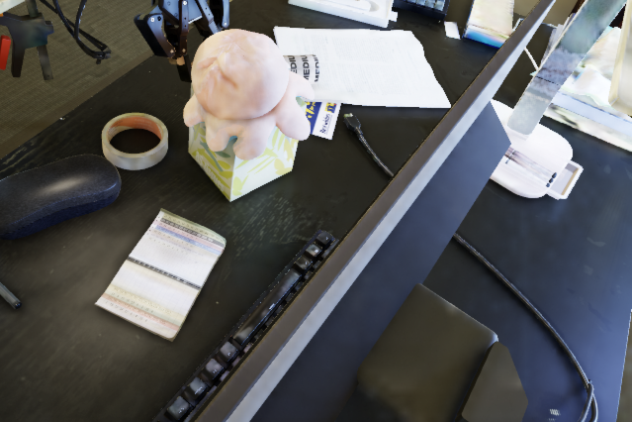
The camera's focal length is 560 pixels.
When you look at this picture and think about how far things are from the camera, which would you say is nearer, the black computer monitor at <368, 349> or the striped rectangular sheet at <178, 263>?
black computer monitor
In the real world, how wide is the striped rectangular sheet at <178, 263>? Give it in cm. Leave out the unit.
9.9
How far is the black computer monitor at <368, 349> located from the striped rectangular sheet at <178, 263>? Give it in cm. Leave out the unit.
36.4
